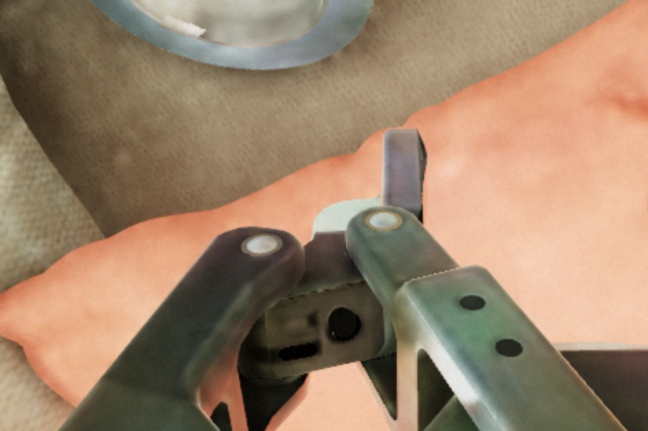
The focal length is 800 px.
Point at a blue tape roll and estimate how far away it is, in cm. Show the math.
Location: (170, 0)
Opposite edges: (89, 0), (373, 0)
Apparent size = 373 − 89 = 284 px
Actual size ≈ 10.6 cm
Depth = focal length × actual size / apparent size = 800 × 10.6 / 284 = 29.9 cm
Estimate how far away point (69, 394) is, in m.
0.262
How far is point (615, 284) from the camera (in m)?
0.222
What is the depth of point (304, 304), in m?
0.116
